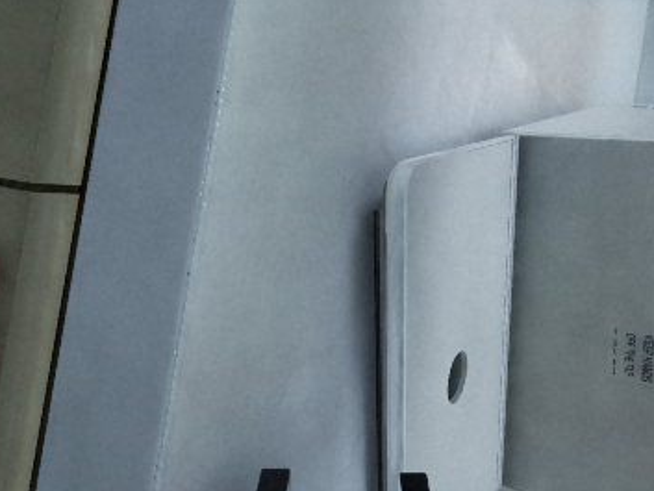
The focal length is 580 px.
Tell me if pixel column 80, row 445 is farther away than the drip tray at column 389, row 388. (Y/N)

N

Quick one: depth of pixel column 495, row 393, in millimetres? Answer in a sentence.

The range from the camera to pixel column 495, row 393 is 265 mm.

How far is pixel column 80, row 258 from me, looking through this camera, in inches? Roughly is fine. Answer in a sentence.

Along the camera's viewing axis, pixel column 80, row 258 is 6 in out.

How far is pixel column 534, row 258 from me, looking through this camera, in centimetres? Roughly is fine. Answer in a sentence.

Measured from the camera, pixel column 534, row 258 is 25 cm away.

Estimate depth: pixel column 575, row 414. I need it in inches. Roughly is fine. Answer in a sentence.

Pixel column 575, row 414 lies at roughly 10 in from the camera.

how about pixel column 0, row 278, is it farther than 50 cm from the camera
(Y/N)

N

